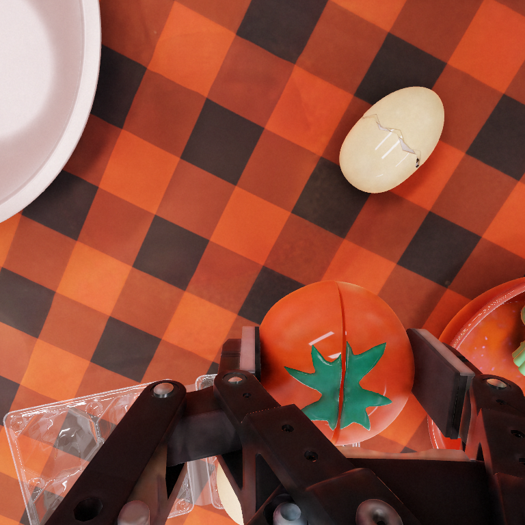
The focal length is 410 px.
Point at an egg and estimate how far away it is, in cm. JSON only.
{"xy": [424, 119], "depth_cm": 21.6}
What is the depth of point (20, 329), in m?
0.30
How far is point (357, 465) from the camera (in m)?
0.08
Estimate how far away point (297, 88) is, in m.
0.25
